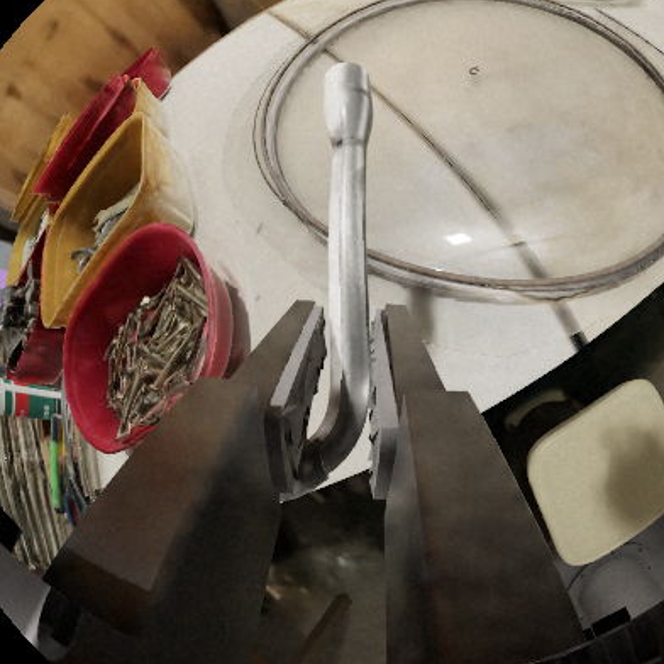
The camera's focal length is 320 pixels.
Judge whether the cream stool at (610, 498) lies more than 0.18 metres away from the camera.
yep

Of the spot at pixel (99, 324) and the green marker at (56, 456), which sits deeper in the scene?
green marker at (56, 456)

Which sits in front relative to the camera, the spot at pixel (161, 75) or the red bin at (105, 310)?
red bin at (105, 310)

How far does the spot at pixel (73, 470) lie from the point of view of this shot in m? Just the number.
0.297

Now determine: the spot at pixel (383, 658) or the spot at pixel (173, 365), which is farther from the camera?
spot at pixel (383, 658)

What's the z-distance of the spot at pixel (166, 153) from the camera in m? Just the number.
0.259

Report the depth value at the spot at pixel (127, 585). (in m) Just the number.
0.012

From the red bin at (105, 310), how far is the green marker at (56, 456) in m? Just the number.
0.269

